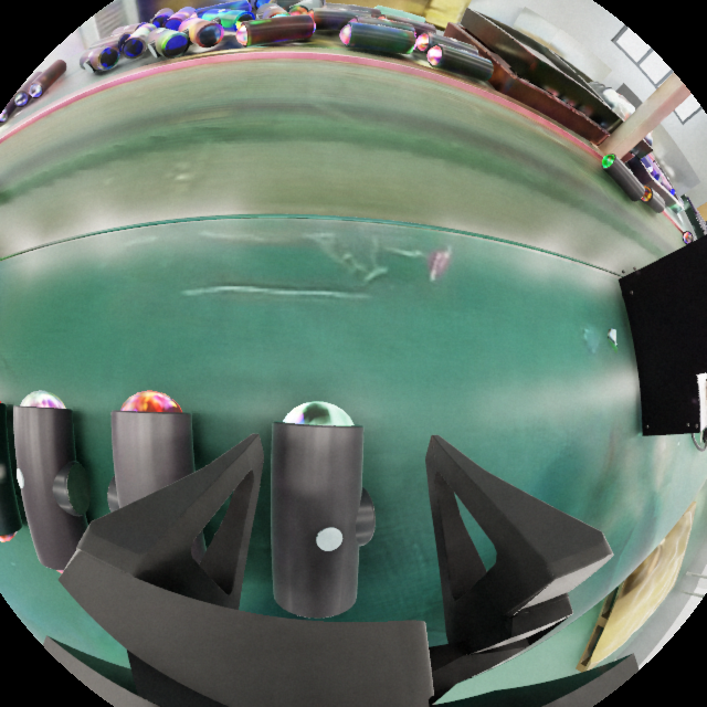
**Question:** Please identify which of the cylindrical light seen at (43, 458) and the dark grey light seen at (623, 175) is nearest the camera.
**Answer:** cylindrical light

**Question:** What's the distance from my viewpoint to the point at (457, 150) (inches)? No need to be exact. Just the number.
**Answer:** 9

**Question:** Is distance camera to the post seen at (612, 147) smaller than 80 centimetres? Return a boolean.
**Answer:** true

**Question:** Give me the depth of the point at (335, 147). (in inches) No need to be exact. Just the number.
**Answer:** 8

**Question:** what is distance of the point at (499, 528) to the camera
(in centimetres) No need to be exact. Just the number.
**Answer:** 5

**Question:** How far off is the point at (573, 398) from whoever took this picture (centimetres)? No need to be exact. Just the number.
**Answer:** 20

